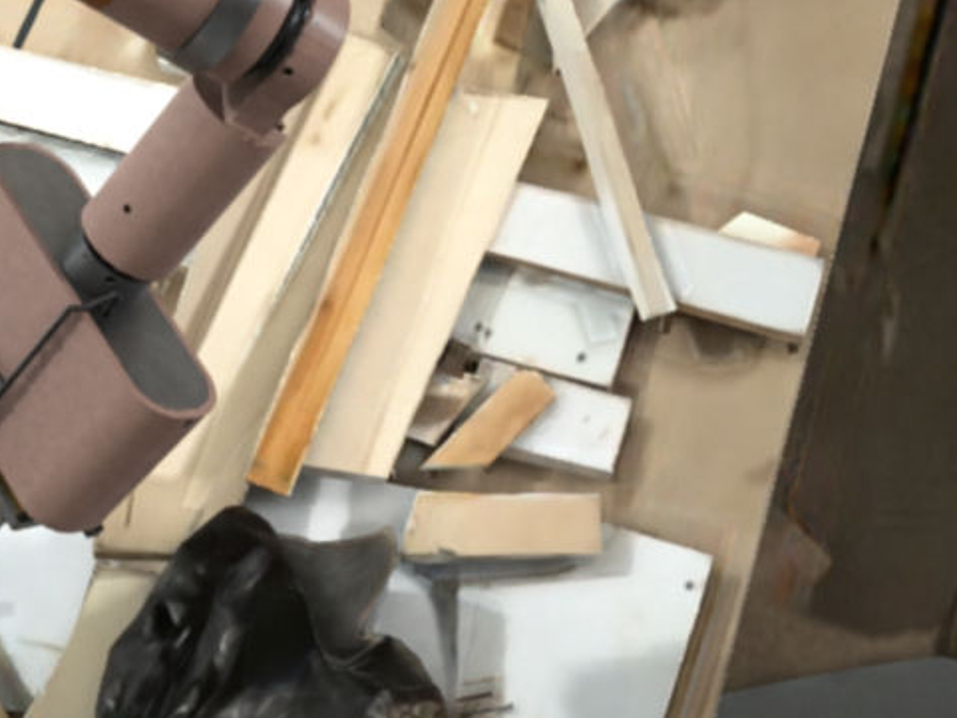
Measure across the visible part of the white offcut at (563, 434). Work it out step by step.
Real span ≈ 5.7 cm
Opposite edges: (554, 469), (578, 383)
Span in the image = √((578 - 554)² + (469 - 383)²) = 89 px
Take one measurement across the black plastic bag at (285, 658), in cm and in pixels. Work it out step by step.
Real span ≈ 18.3 cm
Opposite edges: (107, 658), (419, 658)
Span in the image = 419 - 107 = 312 px
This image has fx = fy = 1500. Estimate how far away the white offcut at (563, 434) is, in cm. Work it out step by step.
Depth = focal length × real span / span in the image = 1500 × 5.7 / 89 = 96.1 cm
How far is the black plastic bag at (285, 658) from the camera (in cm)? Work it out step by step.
Depth = focal length × real span / span in the image = 1500 × 18.3 / 312 = 88.0 cm
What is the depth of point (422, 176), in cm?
99.0
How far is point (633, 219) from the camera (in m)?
0.98
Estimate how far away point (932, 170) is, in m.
1.80
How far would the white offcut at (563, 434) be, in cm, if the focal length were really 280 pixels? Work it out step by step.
Depth = focal length × real span / span in the image = 280 × 5.7 / 89 = 17.9 cm
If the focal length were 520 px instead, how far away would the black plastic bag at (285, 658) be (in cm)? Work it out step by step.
Depth = focal length × real span / span in the image = 520 × 18.3 / 312 = 30.5 cm
